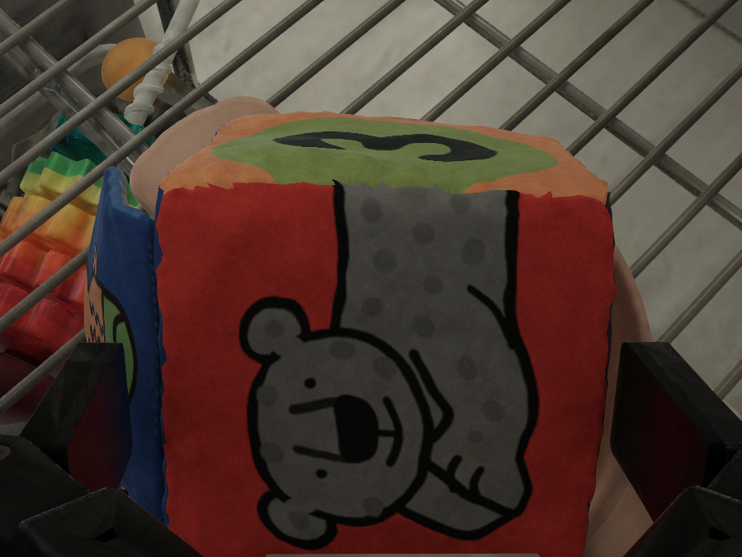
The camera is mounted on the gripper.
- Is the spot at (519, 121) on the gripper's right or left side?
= right
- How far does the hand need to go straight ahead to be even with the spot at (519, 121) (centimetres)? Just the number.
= 13.6
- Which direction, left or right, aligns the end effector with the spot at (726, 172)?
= right
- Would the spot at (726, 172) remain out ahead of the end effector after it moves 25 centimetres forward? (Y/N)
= N
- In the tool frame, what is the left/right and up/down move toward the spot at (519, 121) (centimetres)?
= 5.5 to the right / 2.4 up
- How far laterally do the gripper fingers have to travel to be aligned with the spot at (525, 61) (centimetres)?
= 6.0 to the right
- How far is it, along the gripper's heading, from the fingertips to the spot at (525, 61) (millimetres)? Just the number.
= 158
